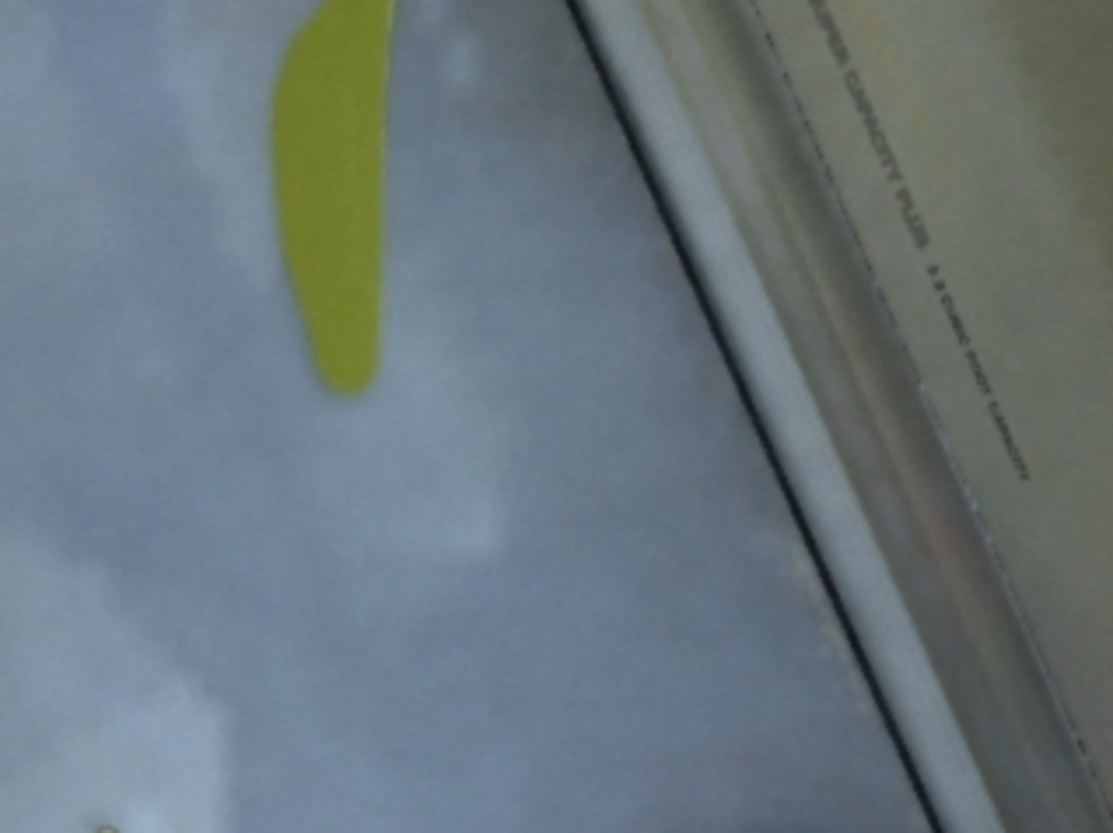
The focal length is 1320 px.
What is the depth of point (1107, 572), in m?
0.233
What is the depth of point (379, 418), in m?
0.281
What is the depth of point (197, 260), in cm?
28.1
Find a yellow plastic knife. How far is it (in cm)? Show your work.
Pixel: (313, 159)
Edge pixels: (283, 63), (387, 70)
Apparent size = √((387 − 283)² + (70 − 63)²) = 104 px
Real size ≈ 2.2 cm
Distance = focal length × real size / apparent size = 1320 × 2.2 / 104 = 27.9 cm
